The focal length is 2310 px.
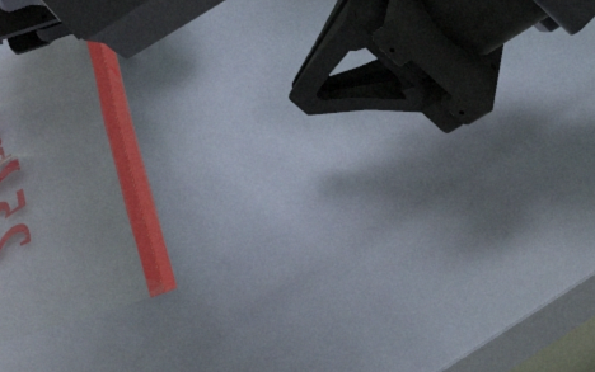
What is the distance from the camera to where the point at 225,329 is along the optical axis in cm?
106.4

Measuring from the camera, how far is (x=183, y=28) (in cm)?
126.3

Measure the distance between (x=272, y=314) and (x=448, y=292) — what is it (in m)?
0.08

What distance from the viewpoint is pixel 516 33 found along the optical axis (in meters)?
1.03

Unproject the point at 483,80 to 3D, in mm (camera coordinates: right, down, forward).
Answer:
(83, -47, 1030)

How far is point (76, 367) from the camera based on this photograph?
3.509ft

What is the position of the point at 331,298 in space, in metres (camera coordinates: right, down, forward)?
(0.015, 0.052, 1.062)

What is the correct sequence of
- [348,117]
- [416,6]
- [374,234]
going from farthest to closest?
1. [348,117]
2. [374,234]
3. [416,6]

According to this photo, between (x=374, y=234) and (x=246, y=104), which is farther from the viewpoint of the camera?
(x=246, y=104)

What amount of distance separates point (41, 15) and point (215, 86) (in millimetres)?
99

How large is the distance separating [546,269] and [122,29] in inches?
12.20

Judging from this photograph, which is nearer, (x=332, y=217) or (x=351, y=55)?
(x=332, y=217)

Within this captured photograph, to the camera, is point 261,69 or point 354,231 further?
point 261,69

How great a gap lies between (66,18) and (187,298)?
310mm

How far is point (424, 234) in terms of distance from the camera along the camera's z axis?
1081 mm

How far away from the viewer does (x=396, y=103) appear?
106.8 centimetres

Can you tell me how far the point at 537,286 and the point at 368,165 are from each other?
133 mm

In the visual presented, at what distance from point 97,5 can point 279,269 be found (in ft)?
1.05

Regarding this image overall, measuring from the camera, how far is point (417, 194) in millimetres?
1104

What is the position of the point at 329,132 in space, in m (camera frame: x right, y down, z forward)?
(0.016, -0.027, 1.159)

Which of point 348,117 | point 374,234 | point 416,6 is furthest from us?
point 348,117

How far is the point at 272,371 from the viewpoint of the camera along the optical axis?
3.394 feet

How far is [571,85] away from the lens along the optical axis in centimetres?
114.0
